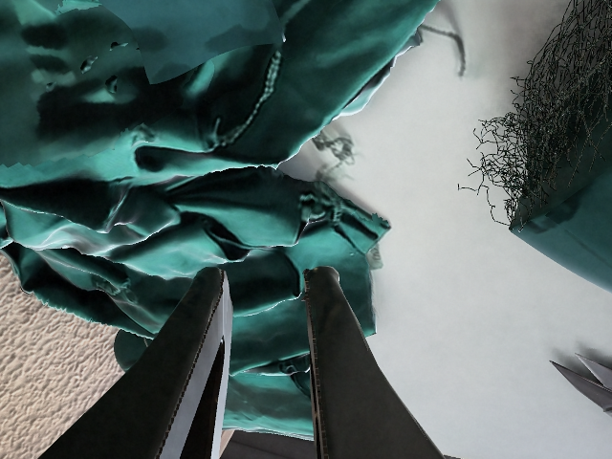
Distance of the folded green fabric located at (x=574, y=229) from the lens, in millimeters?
164 mm
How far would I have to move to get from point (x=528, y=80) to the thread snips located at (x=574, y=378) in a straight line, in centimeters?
17.4 cm
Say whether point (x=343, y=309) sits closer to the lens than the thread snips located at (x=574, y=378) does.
Yes
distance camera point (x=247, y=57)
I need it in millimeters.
200 mm
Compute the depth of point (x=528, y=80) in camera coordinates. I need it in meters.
0.196 m
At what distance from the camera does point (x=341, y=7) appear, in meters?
0.180 m
